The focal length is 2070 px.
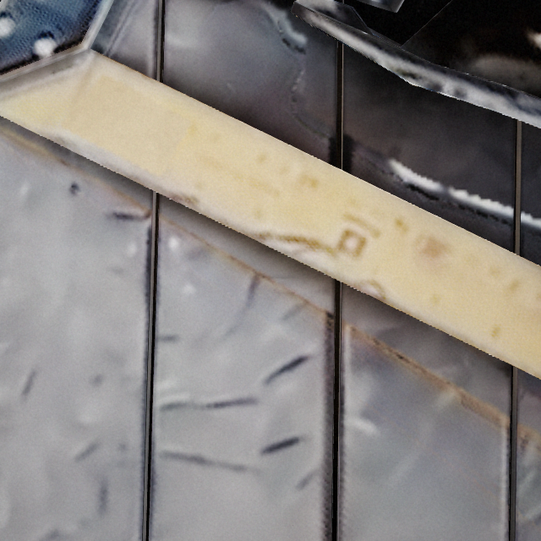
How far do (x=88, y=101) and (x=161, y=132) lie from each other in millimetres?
32

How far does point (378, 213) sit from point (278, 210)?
1.53 inches

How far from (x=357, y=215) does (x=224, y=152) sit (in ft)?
0.190

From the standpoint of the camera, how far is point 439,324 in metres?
0.788

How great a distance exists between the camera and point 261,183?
803mm

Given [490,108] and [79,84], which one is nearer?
[490,108]

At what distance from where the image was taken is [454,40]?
778mm

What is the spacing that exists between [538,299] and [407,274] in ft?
0.165

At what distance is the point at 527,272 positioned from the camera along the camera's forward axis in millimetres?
785

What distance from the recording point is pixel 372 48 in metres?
0.774

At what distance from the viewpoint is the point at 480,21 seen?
77.6 cm

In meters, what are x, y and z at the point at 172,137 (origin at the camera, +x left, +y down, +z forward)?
(0.038, -0.052, 0.809)

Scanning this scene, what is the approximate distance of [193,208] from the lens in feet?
2.643

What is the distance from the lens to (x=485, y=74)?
0.778 m

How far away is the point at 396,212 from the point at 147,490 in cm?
15.4

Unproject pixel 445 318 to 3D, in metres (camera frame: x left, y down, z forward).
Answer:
(-0.067, 0.018, 0.788)

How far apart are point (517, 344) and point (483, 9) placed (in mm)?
127

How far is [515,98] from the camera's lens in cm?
76.4

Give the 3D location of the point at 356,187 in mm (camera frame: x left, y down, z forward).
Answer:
(-33, -32, 797)
